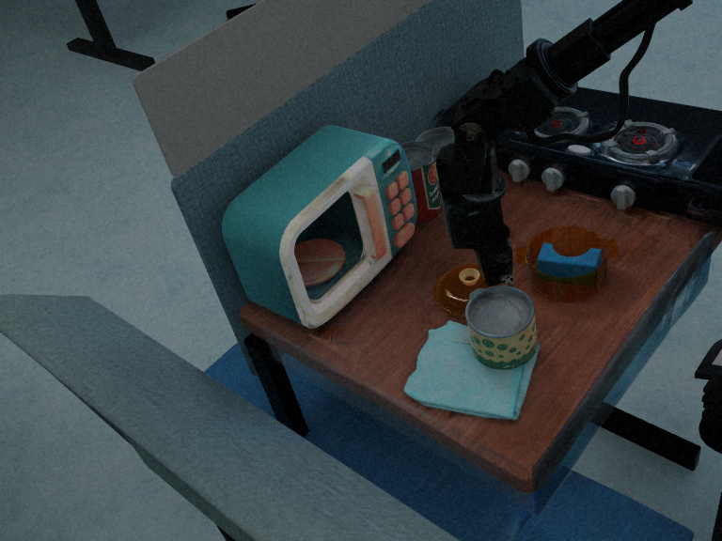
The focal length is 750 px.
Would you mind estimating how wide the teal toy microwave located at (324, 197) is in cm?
It's about 24.1 cm across.
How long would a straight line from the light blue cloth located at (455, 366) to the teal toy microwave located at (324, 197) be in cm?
That's roughly 22.0 cm.
